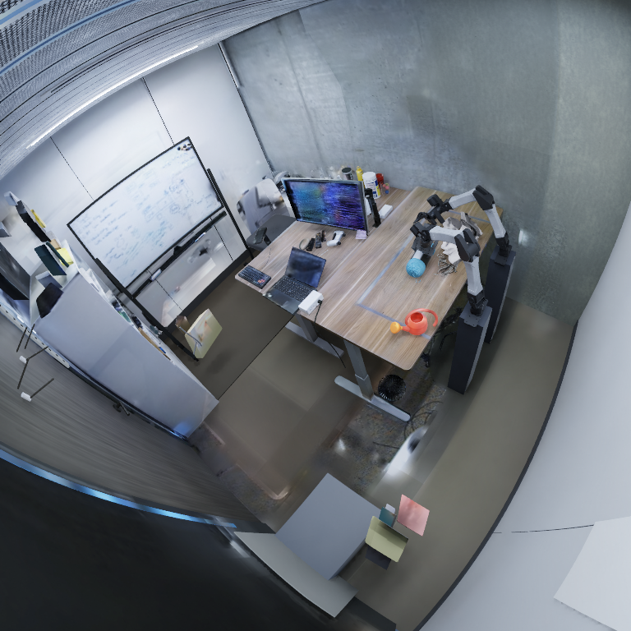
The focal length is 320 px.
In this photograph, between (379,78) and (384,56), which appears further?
(379,78)

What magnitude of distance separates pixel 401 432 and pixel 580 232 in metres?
1.887

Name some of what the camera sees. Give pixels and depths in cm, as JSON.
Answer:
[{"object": "keyboard", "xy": [255, 276], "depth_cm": 225.4}, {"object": "floor fan", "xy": [390, 384], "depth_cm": 225.9}, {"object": "red watering can", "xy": [413, 324], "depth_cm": 151.1}, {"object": "laptop", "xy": [285, 293], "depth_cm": 206.8}]

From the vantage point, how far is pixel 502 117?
1.466 metres

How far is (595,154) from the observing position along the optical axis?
1.176m

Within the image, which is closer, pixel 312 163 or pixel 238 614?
pixel 238 614

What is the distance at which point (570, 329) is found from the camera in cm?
212.0

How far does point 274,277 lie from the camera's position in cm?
222.8

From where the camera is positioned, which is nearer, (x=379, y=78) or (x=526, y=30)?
(x=526, y=30)

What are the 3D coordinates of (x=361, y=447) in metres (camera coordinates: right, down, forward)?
(0.326, 0.927, 2.112)

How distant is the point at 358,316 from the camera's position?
1.729 metres

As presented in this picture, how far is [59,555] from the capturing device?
0.393 meters

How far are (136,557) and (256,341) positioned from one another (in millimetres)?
2394

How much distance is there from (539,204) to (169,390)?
116.59 inches

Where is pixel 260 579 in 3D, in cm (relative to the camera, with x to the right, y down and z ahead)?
(-23.4, 111.4, 101.8)

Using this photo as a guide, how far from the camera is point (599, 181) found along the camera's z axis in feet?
4.146

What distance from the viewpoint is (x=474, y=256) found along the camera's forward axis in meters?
1.324

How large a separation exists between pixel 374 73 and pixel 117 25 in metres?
1.944
